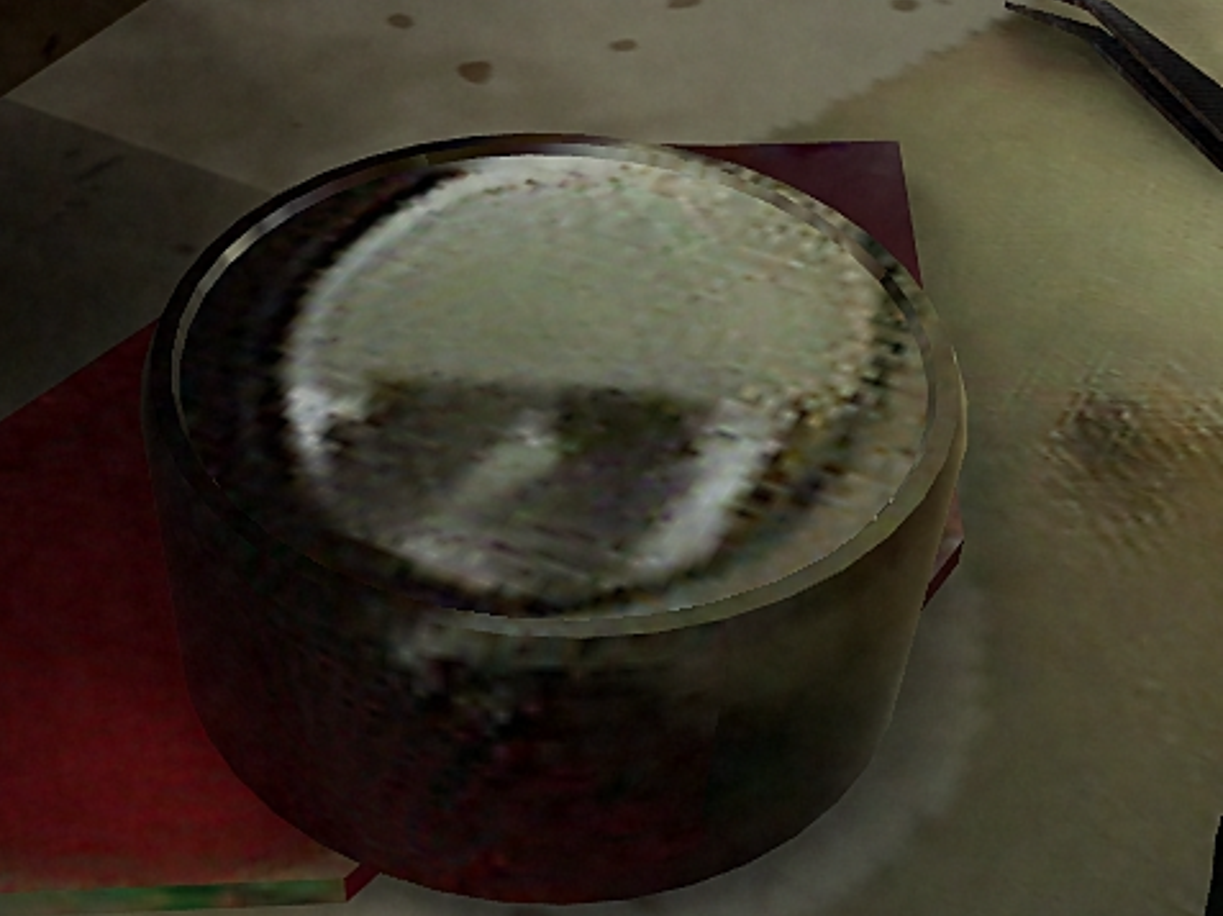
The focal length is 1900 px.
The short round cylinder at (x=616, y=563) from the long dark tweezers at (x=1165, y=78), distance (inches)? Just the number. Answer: 4.9
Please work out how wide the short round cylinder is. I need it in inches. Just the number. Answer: 2.1
